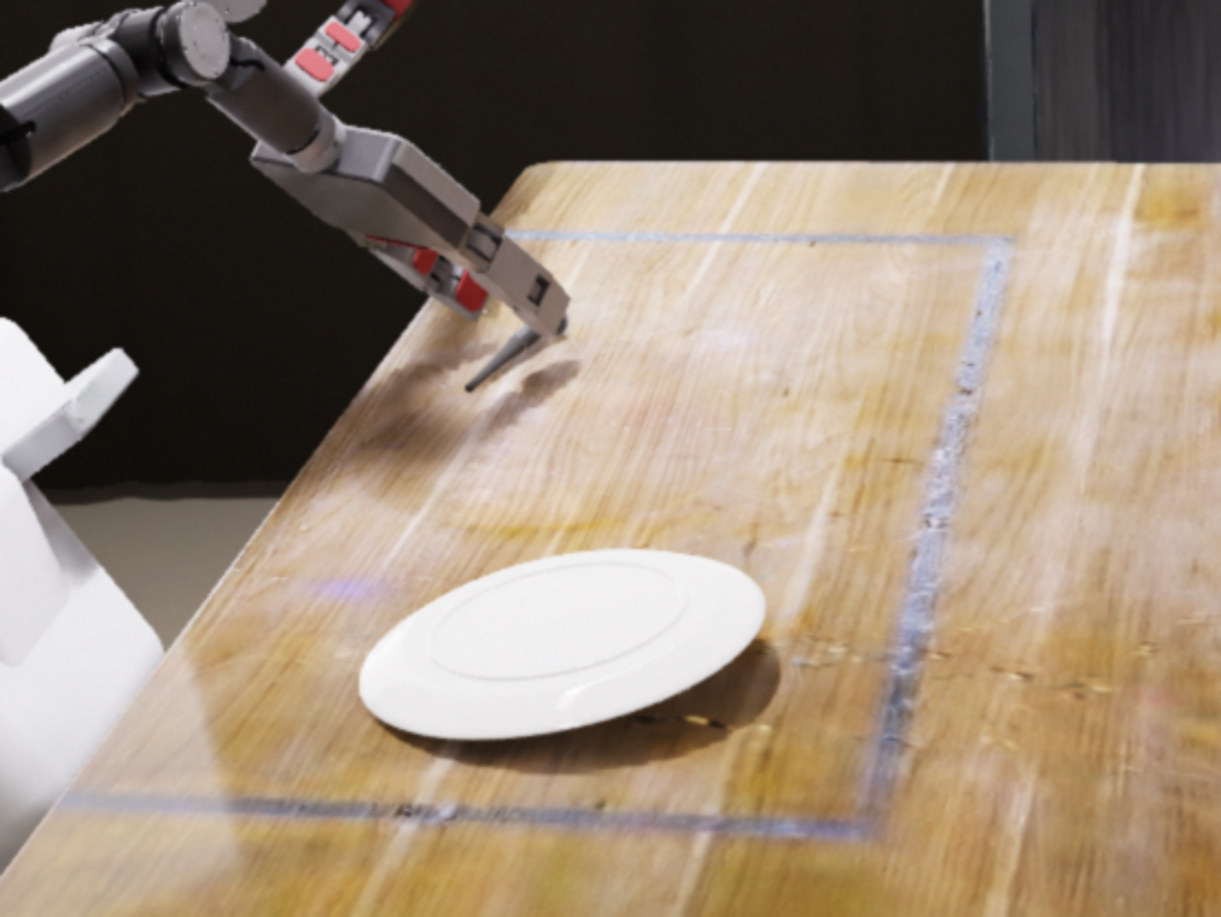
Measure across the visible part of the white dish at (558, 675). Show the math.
Physical span ~ 25.9 cm
Edges: (359, 683), (764, 602)
Span in the image = sqrt((764 - 359)**2 + (683 - 602)**2) = 413 px
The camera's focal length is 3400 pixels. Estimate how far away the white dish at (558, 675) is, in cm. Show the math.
Distance = focal length * physical span / span in the image = 3400 * 25.9 / 413 = 213.2 cm
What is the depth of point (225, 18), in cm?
292.7
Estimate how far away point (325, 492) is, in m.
2.452
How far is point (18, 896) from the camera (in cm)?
191.1
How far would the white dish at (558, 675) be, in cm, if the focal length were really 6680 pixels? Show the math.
Distance = focal length * physical span / span in the image = 6680 * 25.9 / 413 = 418.9 cm
